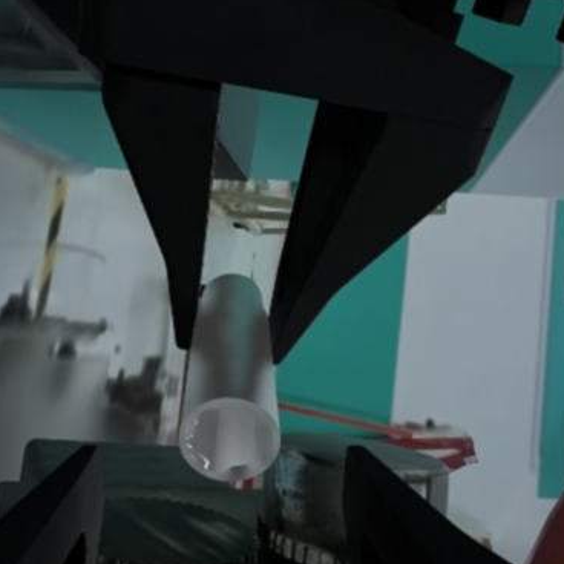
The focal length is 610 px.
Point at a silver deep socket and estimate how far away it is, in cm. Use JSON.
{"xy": [238, 347], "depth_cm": 13.7}
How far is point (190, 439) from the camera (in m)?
0.123
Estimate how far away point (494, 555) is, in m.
0.071
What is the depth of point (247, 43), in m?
0.097
